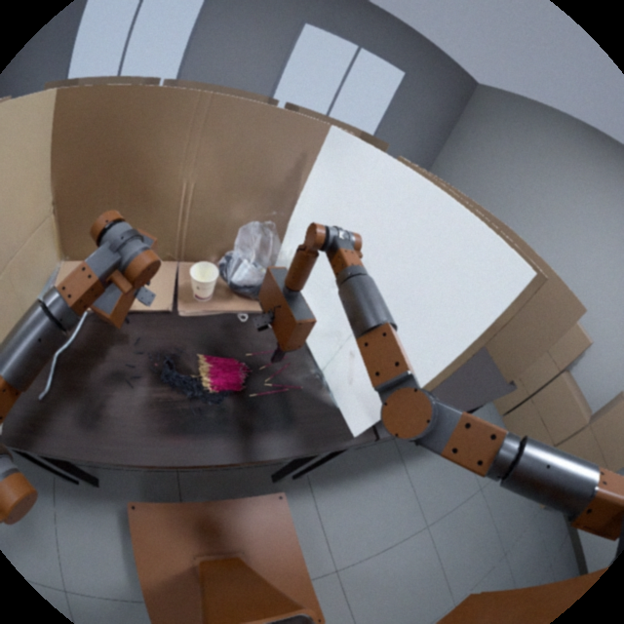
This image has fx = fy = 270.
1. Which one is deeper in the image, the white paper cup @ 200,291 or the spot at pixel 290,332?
white paper cup @ 200,291
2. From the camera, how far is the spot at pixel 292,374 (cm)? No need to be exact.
64
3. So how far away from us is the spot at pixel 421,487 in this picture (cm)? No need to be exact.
126
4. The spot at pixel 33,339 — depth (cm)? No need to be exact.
16
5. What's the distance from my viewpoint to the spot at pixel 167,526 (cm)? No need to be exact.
58
